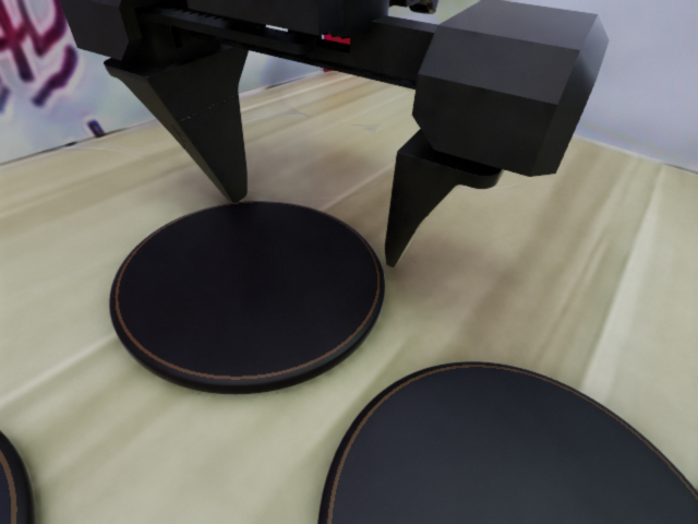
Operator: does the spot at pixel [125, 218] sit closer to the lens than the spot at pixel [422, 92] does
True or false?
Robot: false
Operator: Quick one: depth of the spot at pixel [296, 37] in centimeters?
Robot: 13.3 cm
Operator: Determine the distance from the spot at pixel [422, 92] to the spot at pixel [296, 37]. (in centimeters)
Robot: 5.6 cm
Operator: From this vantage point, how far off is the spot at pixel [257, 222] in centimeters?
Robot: 19.6 cm
